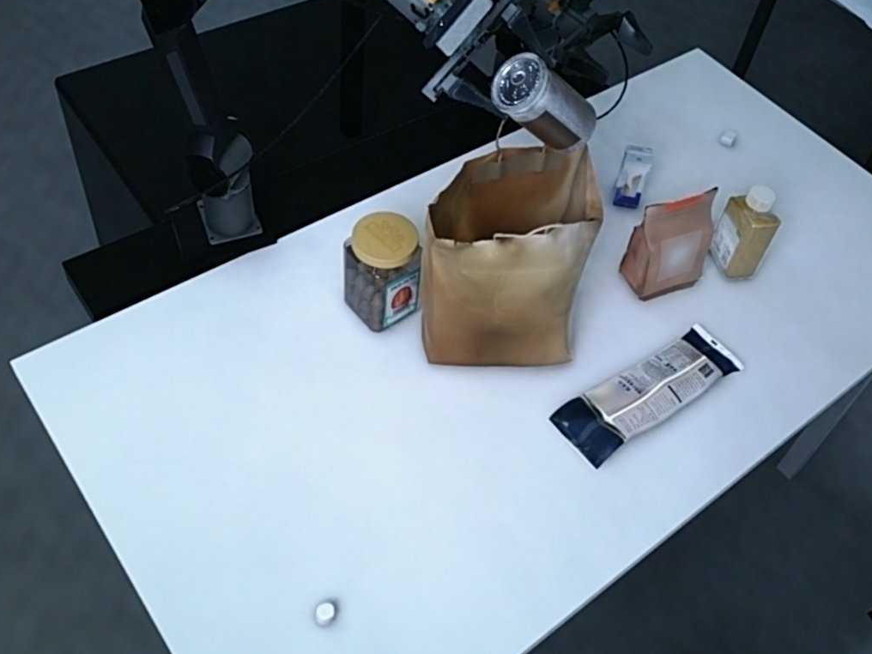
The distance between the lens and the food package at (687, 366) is 1.34 m.
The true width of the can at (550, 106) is 0.07 m.
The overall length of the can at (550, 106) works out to 0.14 m.
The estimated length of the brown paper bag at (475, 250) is 0.31 m.
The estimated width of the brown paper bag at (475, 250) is 0.22 m.
